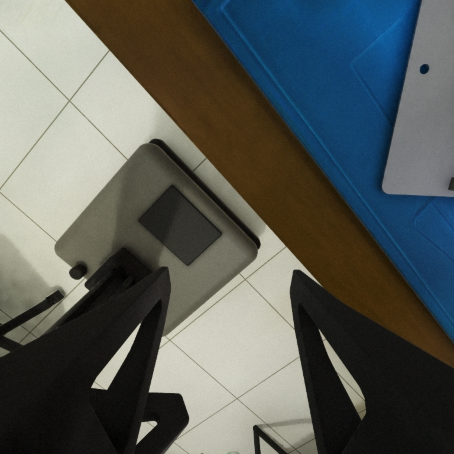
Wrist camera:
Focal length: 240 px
Could you work out the full three-part move from my fingertips to the spot at pixel (375, 210) (mm)? Answer in a sentence.
Answer:
Move 84 mm to the right, 15 mm up and 44 mm forward.
How much do the fingers need to go left or right to get in line with the spot at pixel (410, 274) (mm)? Answer in a sentence.
Answer:
It comes to 110 mm to the right.
As the gripper's camera sees it, which way, up or down, to aim at the spot at pixel (251, 153)? Answer in a sentence.
Answer:
Camera frame says up.
How far is the spot at pixel (251, 153) displaced sideways from the gripper fingers (mm)? Tell me briefly.
Answer:
Approximately 11 mm to the right.
